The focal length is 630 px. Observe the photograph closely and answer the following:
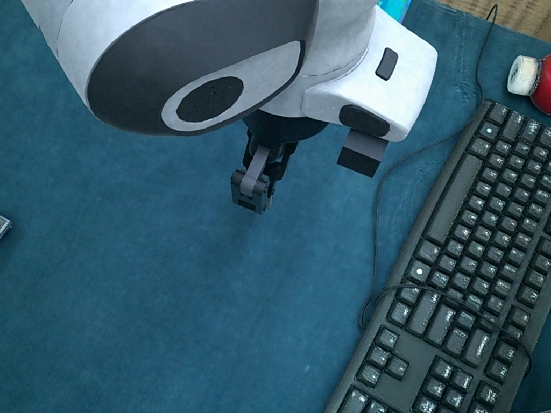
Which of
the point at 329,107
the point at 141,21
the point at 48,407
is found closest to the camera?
the point at 141,21

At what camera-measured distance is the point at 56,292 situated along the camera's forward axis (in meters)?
0.61

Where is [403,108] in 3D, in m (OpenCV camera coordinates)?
(0.075, -0.057, 0.367)

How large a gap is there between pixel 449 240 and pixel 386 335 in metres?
0.12

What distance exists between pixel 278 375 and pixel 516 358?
0.23m

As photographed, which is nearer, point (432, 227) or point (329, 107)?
point (329, 107)

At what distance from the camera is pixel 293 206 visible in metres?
0.66

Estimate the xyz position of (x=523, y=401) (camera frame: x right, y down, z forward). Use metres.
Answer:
(0.234, 0.185, 0.593)

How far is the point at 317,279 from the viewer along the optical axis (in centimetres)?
63.1

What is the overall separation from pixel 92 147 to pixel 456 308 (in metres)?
0.41

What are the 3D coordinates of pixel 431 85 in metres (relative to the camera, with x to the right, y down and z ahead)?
(0.180, -0.140, 0.726)

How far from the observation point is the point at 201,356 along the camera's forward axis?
1.957ft

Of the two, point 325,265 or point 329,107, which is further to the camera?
point 325,265

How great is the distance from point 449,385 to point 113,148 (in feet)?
1.37

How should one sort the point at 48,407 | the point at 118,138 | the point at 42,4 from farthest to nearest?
1. the point at 118,138
2. the point at 48,407
3. the point at 42,4

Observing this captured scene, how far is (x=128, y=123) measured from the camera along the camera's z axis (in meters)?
0.28

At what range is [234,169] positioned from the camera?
0.67m

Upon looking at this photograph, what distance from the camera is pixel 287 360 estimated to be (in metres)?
0.60

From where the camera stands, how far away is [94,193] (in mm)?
656

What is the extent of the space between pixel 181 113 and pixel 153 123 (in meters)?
0.01

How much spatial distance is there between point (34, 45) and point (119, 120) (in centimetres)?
51.8

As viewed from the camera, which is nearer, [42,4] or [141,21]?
[141,21]

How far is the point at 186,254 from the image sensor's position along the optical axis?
635 millimetres
